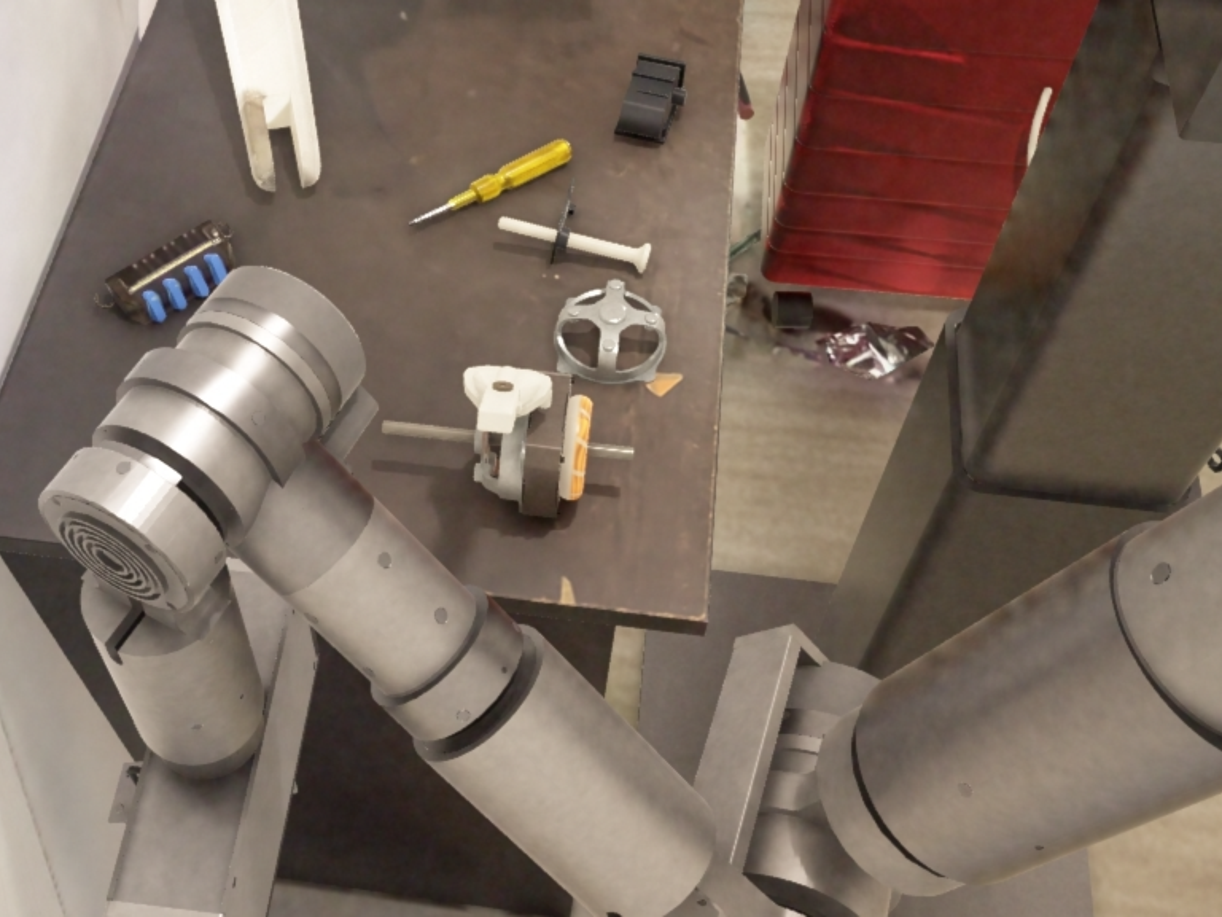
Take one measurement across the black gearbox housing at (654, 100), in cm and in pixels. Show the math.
Actual span ≈ 6.4 cm
Endpoints: (643, 139), (667, 57)
Span in the image = √((667 − 643)² + (139 − 57)²) = 85 px
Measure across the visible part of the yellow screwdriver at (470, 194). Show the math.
Actual span ≈ 13.3 cm
Endpoints: (409, 225), (571, 146)
Span in the image = √((571 − 409)² + (225 − 146)²) = 180 px
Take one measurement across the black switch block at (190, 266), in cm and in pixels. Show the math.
Actual span ≈ 8.6 cm
Endpoints: (121, 307), (230, 244)
Span in the image = √((230 − 121)² + (307 − 244)²) = 126 px
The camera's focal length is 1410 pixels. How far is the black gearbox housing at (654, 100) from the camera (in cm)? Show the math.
Distance from the camera = focal length × actual span ÷ span in the image = 1410 × 6.4 ÷ 85 = 106.2 cm
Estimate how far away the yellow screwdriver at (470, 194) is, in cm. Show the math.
Distance from the camera = focal length × actual span ÷ span in the image = 1410 × 13.3 ÷ 180 = 104.2 cm
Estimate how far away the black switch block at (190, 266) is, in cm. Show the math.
Distance from the camera = focal length × actual span ÷ span in the image = 1410 × 8.6 ÷ 126 = 96.2 cm
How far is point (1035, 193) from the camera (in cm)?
85.8
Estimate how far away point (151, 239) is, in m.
1.00
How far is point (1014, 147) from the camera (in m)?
1.63
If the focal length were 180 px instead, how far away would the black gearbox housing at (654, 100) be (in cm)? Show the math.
Distance from the camera = focal length × actual span ÷ span in the image = 180 × 6.4 ÷ 85 = 13.6 cm
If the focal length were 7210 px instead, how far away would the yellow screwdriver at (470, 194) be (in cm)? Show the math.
Distance from the camera = focal length × actual span ÷ span in the image = 7210 × 13.3 ÷ 180 = 532.7 cm
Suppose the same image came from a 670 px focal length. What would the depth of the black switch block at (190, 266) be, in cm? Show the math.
Distance from the camera = focal length × actual span ÷ span in the image = 670 × 8.6 ÷ 126 = 45.7 cm
